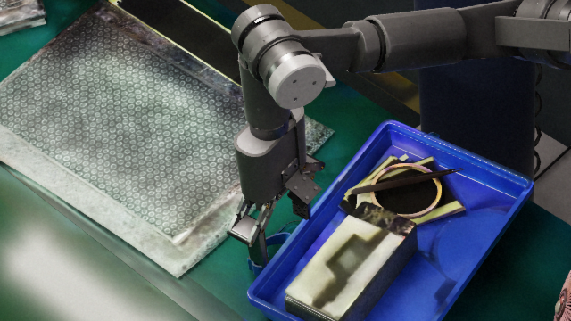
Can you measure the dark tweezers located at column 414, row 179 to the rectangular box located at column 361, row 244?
Somewhere around 14 centimeters.
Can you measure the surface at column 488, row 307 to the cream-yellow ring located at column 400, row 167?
Somewhere around 22 centimeters.
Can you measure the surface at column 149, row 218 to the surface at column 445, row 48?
Somewhere around 51 centimeters.
